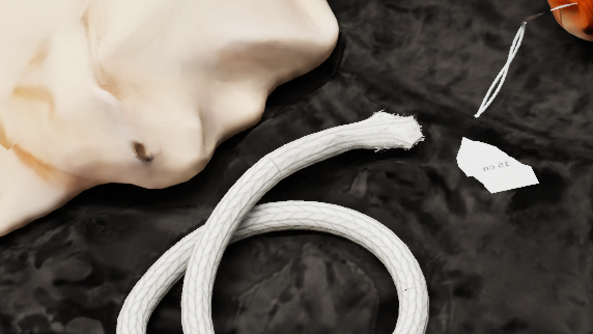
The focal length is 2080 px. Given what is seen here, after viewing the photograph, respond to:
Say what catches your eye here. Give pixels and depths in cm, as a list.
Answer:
- white rope (411, 280): 91.6 cm
- peach pink cloth (102, 17): 96.7 cm

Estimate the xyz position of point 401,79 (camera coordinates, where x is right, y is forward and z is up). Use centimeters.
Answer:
(5.0, 99.8, 4.2)

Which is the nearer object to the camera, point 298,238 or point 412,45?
point 298,238

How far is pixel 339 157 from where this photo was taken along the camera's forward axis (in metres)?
0.97

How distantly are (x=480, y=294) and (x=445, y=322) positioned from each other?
0.072 feet

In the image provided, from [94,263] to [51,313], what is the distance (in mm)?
31

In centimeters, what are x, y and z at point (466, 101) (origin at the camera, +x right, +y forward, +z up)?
(8.1, 99.0, 3.1)

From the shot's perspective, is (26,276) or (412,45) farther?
(412,45)

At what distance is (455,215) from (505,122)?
0.06 m

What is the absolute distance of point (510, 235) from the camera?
0.94 meters

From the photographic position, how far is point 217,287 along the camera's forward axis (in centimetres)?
94.0

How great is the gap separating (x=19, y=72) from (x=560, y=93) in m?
0.26

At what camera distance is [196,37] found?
961 mm

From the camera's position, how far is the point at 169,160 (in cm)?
94.4

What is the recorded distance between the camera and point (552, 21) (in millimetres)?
1016

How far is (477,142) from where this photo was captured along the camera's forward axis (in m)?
0.97

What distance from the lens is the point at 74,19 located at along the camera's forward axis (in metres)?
0.97
